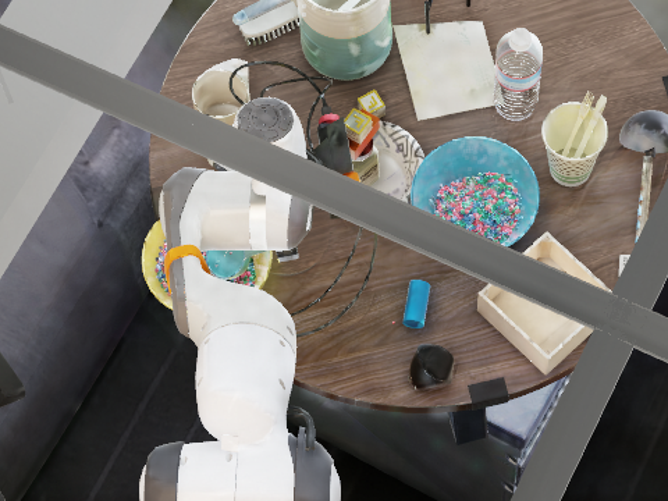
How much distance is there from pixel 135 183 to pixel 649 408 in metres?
1.021

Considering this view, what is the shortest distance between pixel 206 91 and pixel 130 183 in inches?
32.16

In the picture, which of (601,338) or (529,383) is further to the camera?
(529,383)

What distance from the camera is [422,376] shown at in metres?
2.881

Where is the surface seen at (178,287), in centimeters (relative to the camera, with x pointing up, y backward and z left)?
(-4.2, -248.1, 17.7)

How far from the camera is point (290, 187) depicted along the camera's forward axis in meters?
1.145

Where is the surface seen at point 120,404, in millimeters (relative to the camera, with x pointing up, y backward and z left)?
(-284, -4010, 395)

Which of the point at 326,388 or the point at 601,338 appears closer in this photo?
the point at 601,338

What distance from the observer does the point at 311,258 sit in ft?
9.830

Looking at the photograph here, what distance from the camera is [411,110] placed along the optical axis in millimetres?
3080

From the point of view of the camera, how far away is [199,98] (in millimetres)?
3037

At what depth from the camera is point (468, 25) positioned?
308.8 cm

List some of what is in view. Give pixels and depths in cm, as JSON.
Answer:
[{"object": "scrubbing brush", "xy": [274, 14], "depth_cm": 312.1}, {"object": "blue bowl", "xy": [430, 178], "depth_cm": 299.4}, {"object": "ladle", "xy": [651, 123], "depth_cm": 297.8}, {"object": "blue cylinder", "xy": [412, 309], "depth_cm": 292.9}, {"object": "yellow bowl", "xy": [153, 234], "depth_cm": 295.2}, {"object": "water bottle", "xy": [514, 99], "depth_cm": 299.8}]

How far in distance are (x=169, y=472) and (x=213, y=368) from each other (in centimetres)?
12.2

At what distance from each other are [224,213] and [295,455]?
0.366 metres

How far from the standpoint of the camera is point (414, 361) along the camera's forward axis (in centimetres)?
289.3

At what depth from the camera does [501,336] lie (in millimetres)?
2940

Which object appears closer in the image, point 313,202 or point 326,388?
point 313,202
